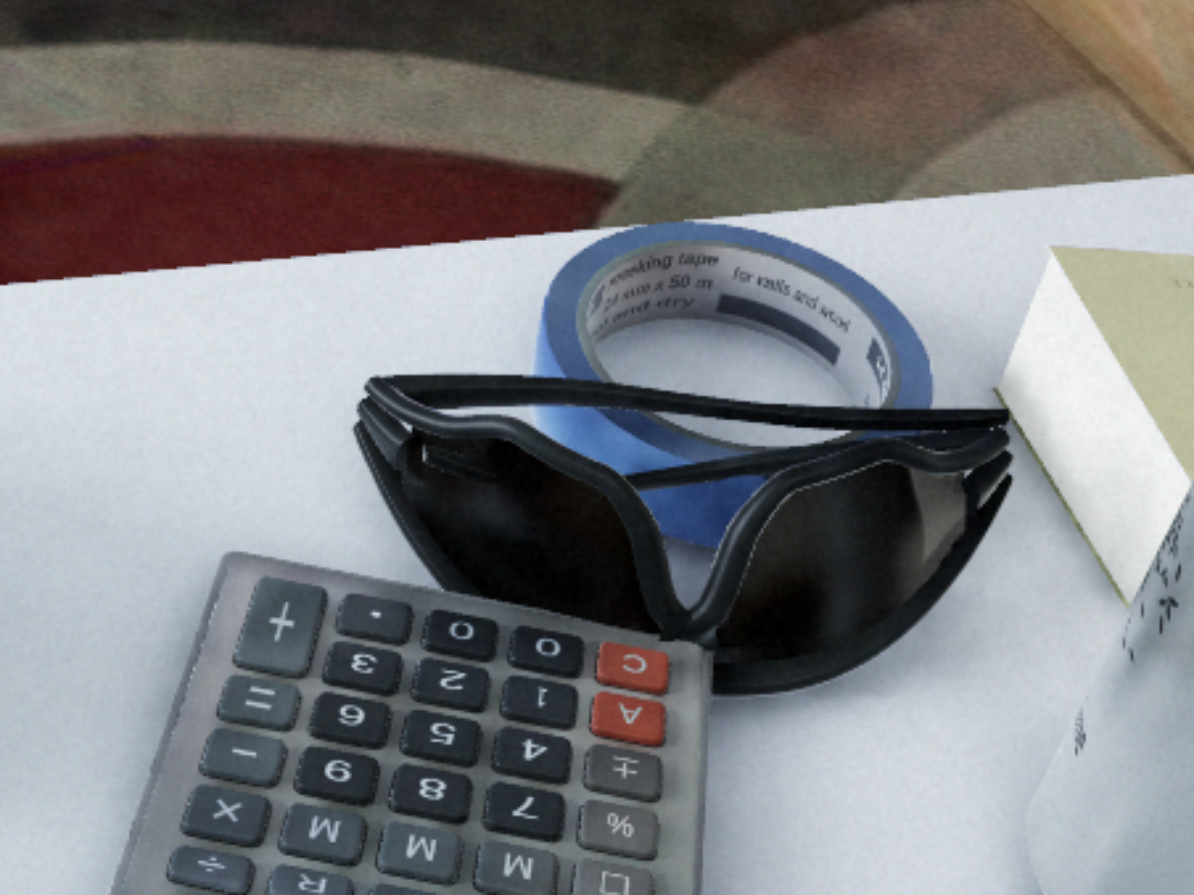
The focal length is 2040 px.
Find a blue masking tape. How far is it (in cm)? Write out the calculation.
Pixel: (767, 289)
Endpoints: (547, 292), (910, 326)
Size in the image = √((910 − 547)² + (326 − 292)²) = 365 px
Actual size ≈ 9.0 cm
Distance from the camera = focal length × actual size / size in the image = 2040 × 9.0 / 365 = 50.3 cm
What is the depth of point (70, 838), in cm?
37.8
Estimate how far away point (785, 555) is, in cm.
42.2
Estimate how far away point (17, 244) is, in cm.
114.3
